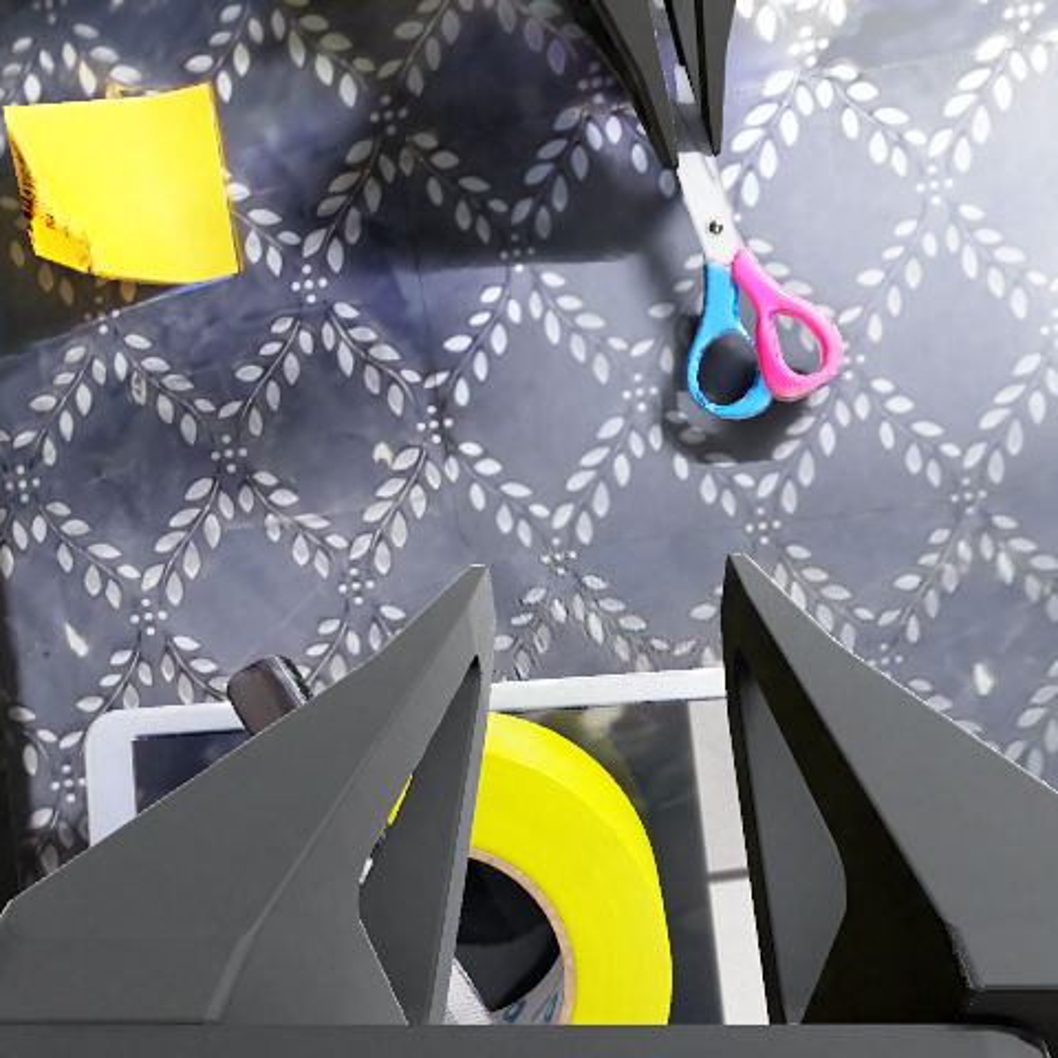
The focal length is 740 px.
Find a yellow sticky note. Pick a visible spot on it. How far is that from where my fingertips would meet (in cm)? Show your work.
Where the fingertips would meet: at (606, 589), depth ≈ 12.3 cm
Yellow sticky note: at (111, 162), depth ≈ 28.9 cm
Forward = object depth - fingertip depth = 28.9 - 12.3 = 16.6 cm
Right of the fingertips ≈ -19.5 cm
Down from the fingertips ≈ -15.2 cm
Total distance = √(forward² + right² + down²) = √(16.6² + (-19.5)² + (-15.2)²) = 29.8 cm
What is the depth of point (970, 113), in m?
0.29
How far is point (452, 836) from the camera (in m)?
0.10
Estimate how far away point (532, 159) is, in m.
0.30
